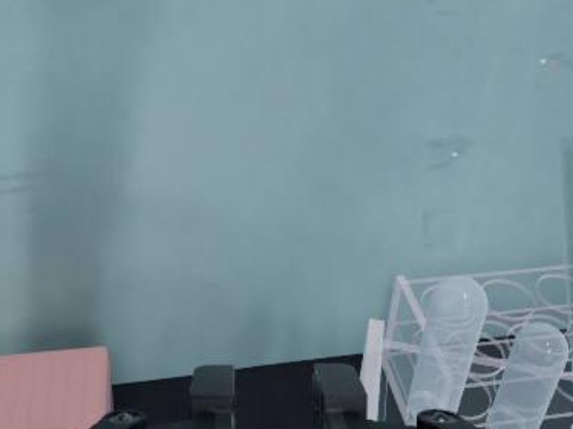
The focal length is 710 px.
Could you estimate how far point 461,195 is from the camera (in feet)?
1.332

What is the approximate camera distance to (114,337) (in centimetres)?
41.9

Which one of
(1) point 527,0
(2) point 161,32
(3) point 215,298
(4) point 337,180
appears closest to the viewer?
(2) point 161,32

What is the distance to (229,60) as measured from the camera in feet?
1.054

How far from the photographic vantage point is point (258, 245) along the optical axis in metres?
0.397

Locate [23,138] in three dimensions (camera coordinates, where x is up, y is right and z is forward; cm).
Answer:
(3.5, -12.2, 32.3)

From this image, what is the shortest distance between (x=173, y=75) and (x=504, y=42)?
0.161 metres

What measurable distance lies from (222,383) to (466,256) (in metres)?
0.326

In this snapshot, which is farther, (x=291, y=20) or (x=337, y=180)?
(x=337, y=180)

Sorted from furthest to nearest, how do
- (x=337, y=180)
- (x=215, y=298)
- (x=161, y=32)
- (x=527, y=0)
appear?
(x=215, y=298), (x=337, y=180), (x=527, y=0), (x=161, y=32)

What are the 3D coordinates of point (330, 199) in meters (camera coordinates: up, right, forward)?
(0.008, 0.023, 0.387)

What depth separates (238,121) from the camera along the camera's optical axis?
343 mm

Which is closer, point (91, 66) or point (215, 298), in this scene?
point (91, 66)

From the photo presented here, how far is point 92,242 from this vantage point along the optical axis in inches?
14.60

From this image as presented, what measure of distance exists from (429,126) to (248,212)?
104 mm

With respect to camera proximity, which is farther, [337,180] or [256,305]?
[256,305]

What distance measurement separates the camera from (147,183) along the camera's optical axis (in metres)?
0.355

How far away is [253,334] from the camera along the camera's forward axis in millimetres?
442

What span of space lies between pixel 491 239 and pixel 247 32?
8.11 inches

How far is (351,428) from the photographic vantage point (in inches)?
4.82

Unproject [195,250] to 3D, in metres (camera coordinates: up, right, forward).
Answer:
(-0.020, -0.050, 0.389)

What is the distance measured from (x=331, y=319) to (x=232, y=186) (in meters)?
0.126
